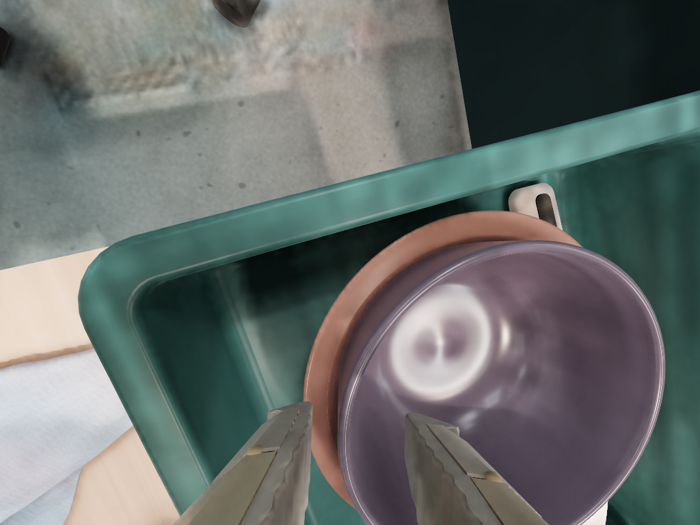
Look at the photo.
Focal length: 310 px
Query: Tell me how to nudge the arm so it's aiming right at the surface at (51,512). Measure in cm. Format: JSON Use signs: + is right and down.
Result: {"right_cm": -16.9, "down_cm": 8.0}
Query: Tell me how to nudge the arm so it's aiming right at the surface at (420,330). Measure in cm. Format: JSON Positive means right and down.
Result: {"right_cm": 3.8, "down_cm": -1.5}
Query: Tell me how to nudge the arm so it's aiming right at the surface at (543,147). Measure in cm. Format: JSON Count right and down as positive.
Result: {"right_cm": 6.8, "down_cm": -10.8}
